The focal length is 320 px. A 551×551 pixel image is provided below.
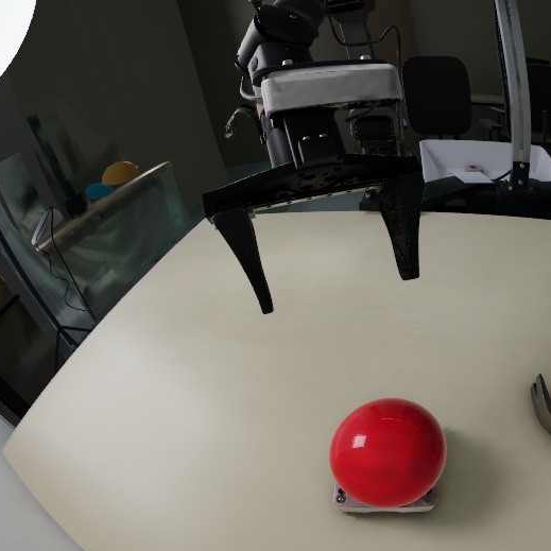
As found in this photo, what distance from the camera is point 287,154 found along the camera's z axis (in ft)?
0.673

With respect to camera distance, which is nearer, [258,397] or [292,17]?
[292,17]

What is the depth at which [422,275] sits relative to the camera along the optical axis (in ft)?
1.378

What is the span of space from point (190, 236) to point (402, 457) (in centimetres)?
66.5

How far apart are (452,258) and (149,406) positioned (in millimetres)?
477

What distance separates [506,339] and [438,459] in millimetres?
204

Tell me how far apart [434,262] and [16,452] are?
27.70 inches

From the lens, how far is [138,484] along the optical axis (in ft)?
0.846

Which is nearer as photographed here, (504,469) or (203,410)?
(504,469)

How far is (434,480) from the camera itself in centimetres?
16.6

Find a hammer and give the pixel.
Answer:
[547,412]

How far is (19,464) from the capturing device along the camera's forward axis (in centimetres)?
28.8

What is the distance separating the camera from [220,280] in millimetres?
536

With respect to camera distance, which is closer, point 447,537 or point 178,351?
point 447,537

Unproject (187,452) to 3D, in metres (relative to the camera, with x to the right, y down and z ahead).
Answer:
(-0.094, 0.182, 0.283)

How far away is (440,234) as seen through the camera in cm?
49.4

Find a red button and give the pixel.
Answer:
(408, 447)

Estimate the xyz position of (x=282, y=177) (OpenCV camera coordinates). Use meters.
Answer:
(0.004, -0.065, 0.203)

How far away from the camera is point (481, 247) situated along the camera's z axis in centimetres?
43.6
